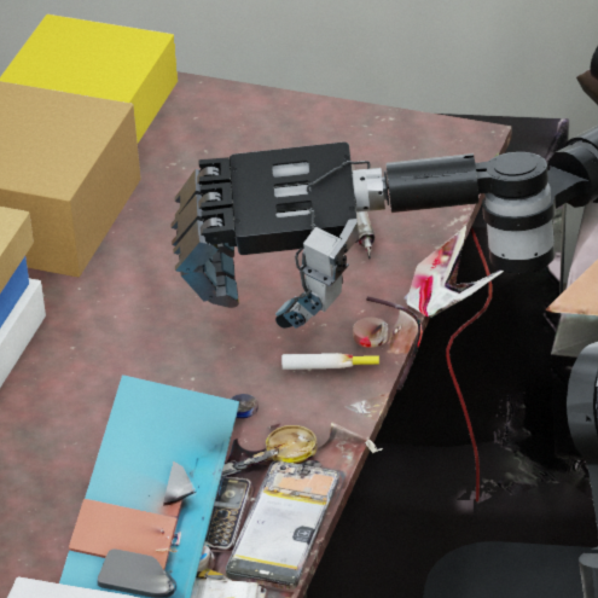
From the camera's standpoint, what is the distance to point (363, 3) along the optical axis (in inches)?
141.79

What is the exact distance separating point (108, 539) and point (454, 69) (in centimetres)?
145.1

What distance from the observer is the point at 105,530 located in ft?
7.867

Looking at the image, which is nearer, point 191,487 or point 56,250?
point 191,487

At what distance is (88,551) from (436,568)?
617 millimetres

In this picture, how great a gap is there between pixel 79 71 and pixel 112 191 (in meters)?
0.208

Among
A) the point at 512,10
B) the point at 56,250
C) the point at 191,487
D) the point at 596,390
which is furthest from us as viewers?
the point at 512,10

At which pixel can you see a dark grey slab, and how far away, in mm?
[143,568], 2362 mm

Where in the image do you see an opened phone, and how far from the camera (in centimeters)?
[286, 534], 242.9 centimeters

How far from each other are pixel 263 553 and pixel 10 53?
1.524 m

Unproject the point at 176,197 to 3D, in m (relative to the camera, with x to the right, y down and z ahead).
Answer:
(-0.125, -0.104, 2.517)

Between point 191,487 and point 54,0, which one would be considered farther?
point 54,0

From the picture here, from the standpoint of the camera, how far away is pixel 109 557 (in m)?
2.365

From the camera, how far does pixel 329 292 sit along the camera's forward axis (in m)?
2.440

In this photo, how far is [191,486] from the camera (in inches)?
96.57

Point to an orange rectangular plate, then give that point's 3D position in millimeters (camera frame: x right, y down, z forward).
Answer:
(134, 534), at (-160, 229, 2399)

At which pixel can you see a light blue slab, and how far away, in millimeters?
(175, 422), 2520 millimeters

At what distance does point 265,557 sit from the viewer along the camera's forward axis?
240.7 cm

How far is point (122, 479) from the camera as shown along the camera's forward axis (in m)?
2.455

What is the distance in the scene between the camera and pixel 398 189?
2431mm

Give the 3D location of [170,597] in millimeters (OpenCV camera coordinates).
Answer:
(-122, 285, 2354)
